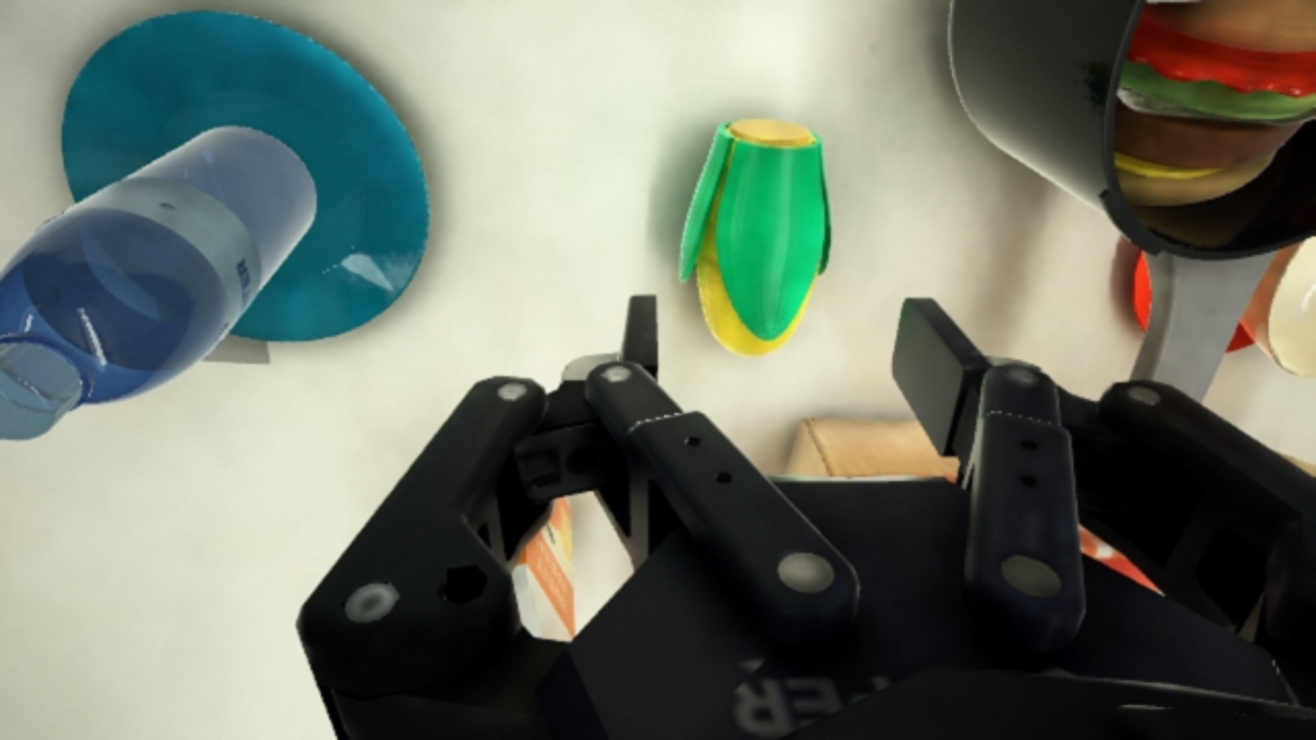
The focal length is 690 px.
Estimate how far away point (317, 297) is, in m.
0.23
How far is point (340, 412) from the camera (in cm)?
25.6
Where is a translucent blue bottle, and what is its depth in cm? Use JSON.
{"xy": [200, 229], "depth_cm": 14.7}
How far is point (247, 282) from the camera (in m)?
0.16
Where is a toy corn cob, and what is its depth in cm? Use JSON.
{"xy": [745, 198], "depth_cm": 19.7}
